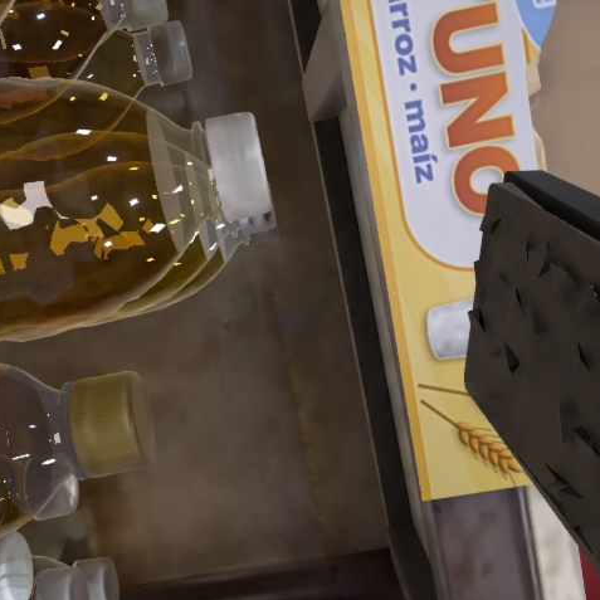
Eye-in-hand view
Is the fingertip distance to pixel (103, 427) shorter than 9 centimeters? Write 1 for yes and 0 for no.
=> 0
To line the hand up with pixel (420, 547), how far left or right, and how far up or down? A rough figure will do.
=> Right: 14 centimeters and down: 28 centimeters.
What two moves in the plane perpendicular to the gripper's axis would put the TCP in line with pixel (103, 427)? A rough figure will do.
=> Left: 2 centimeters and down: 9 centimeters.
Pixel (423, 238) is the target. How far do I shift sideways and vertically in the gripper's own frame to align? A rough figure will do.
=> Right: 6 centimeters and down: 3 centimeters.
